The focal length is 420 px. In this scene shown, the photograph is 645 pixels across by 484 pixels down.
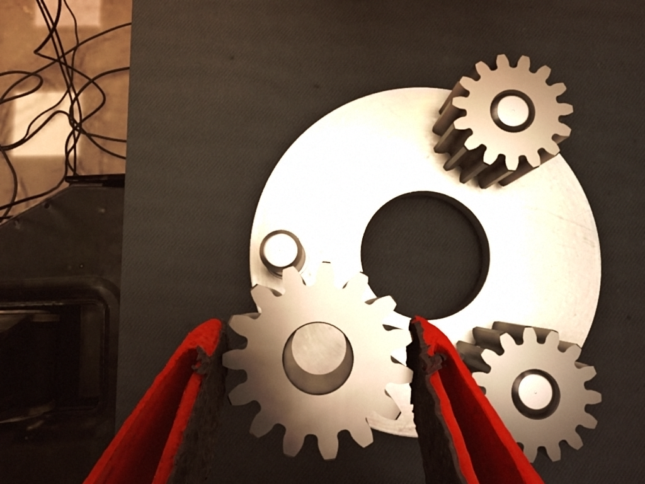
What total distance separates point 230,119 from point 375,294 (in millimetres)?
96

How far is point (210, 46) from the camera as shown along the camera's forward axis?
0.184 metres

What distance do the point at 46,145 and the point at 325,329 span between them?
4.000 ft

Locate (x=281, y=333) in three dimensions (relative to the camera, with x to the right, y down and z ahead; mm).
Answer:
(-9, 20, 93)

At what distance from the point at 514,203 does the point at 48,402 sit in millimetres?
799

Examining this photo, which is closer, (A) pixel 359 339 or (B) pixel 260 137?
(A) pixel 359 339

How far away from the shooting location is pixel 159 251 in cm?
17.3

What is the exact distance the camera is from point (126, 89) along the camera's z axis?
1.123m

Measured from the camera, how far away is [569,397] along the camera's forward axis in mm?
134

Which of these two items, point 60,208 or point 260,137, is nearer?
point 260,137

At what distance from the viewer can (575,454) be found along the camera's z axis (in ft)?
0.540

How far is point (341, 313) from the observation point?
0.094 metres

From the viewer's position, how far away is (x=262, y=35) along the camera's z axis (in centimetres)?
18.5

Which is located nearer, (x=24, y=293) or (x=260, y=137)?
(x=260, y=137)

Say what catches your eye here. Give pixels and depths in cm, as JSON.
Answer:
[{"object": "metal gear", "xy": [271, 360], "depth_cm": 9.2}]

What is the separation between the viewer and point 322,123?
17.2 cm

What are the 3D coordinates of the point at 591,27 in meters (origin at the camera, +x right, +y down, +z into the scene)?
(0.118, -0.094, 0.186)

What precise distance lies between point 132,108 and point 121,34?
117.6 cm
